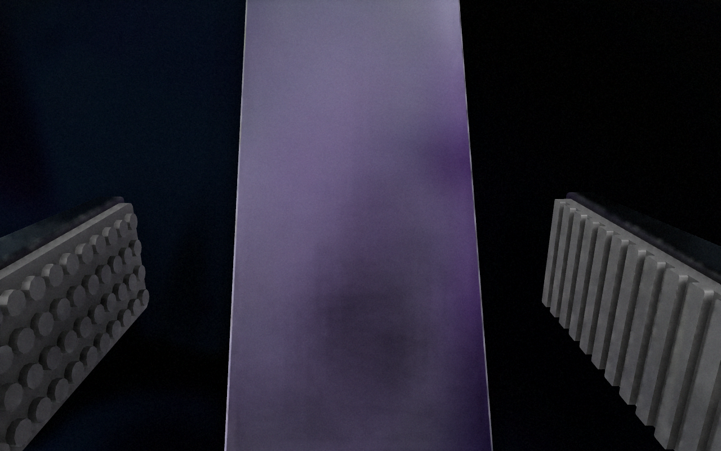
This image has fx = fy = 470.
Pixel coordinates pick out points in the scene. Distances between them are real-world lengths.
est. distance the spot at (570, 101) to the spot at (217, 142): 10.6 cm
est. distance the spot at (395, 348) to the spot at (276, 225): 4.2 cm
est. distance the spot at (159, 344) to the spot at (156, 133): 6.0 cm
